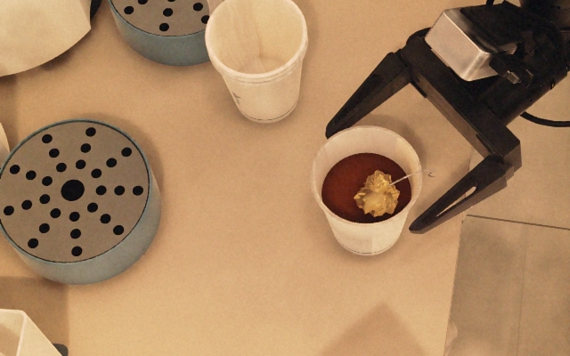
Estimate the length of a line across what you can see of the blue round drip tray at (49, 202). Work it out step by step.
True size ≈ 12.3 cm
Edge pixels: (80, 118), (80, 284)
Size in pixels = 284 - 118 = 166 px
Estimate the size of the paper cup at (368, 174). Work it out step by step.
True size ≈ 8.7 cm
Edge pixels: (334, 234), (394, 132)
Size in pixels = √((394 - 334)² + (234 - 132)²) = 118 px
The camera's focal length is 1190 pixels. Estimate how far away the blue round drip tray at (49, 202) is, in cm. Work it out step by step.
Distance from the camera = focal length × true size / size in pixels = 1190 × 12.3 / 166 = 88.2 cm
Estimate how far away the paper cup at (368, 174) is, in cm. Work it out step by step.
Distance from the camera = focal length × true size / size in pixels = 1190 × 8.7 / 118 = 87.7 cm
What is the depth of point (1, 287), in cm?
88.3
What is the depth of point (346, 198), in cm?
83.3
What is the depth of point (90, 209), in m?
0.859
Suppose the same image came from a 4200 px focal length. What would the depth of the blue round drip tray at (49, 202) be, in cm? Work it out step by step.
Distance from the camera = focal length × true size / size in pixels = 4200 × 12.3 / 166 = 311.2 cm
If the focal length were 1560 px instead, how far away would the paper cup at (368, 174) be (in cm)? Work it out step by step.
Distance from the camera = focal length × true size / size in pixels = 1560 × 8.7 / 118 = 115.0 cm
